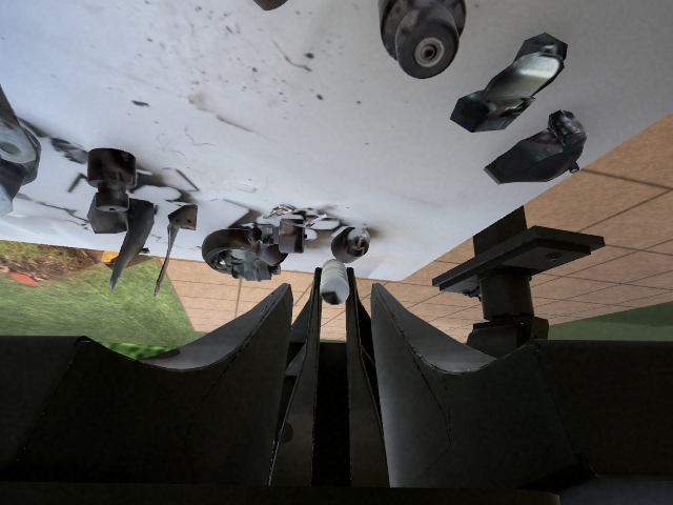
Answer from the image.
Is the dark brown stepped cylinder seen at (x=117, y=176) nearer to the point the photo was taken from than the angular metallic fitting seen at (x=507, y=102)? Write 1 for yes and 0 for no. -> 0
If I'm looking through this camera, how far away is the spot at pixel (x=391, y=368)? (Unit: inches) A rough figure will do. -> 4 in
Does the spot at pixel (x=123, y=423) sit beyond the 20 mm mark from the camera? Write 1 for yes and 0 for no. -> 1
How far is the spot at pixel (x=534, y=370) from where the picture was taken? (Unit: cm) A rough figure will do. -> 3 cm
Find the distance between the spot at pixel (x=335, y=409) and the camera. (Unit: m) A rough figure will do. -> 0.21 m
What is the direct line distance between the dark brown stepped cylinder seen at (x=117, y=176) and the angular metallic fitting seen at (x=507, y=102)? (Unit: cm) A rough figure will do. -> 27 cm
